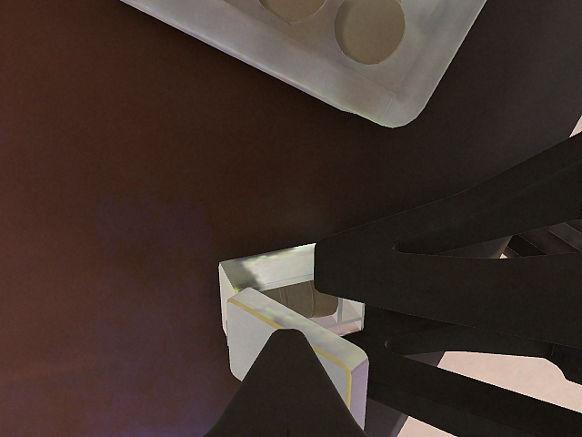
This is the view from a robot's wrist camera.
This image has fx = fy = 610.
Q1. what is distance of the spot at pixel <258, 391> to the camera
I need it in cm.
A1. Around 7 cm

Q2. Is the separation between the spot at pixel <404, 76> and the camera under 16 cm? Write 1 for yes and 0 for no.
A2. 1

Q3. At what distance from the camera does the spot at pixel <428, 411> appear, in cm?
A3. Around 11 cm

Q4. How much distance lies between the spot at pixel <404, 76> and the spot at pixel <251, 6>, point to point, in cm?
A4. Around 3 cm

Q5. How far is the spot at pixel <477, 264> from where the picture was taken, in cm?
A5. Around 10 cm

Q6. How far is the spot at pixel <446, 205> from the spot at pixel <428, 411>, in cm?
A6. Around 4 cm

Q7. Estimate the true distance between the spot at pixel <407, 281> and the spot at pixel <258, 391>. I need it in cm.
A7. Around 4 cm

